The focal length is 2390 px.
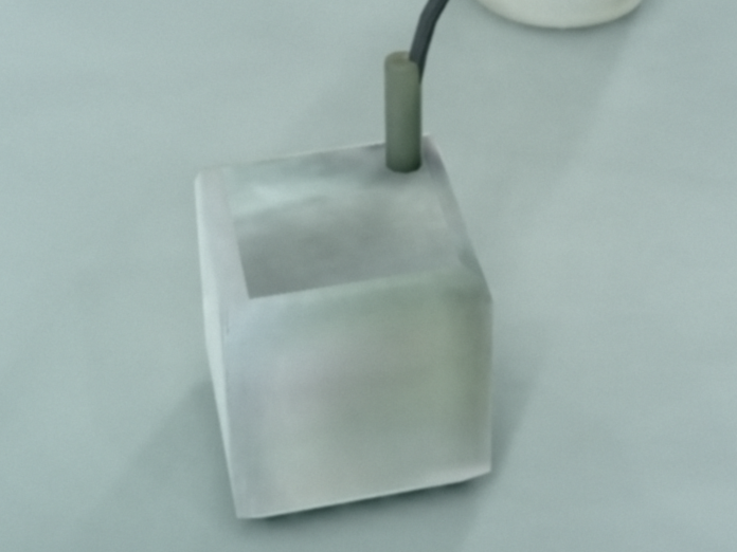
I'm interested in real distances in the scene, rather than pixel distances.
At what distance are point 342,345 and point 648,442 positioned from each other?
0.091 meters

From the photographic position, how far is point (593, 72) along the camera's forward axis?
70.3 centimetres

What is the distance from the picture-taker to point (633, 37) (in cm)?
72.0

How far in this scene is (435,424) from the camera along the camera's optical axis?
53.2 cm

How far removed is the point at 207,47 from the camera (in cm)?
71.7

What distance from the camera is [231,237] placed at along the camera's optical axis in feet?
1.726

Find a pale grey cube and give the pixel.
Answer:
(382, 252)

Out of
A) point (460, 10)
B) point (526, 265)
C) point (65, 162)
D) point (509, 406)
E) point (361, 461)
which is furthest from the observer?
point (460, 10)

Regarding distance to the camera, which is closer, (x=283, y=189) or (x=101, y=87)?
(x=283, y=189)

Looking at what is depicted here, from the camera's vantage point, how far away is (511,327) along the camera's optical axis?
0.601 m

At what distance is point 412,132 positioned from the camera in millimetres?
540

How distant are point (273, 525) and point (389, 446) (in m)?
0.033

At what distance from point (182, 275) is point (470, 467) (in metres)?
0.115

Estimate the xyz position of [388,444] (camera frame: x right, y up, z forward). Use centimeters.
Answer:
(0.4, -3.8, 53.1)

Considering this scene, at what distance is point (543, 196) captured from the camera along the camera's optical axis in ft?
2.131

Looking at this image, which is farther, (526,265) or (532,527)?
(526,265)

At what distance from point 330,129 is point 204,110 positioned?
3.8cm

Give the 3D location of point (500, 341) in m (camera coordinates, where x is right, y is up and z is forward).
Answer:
(0.033, -0.016, 0.596)
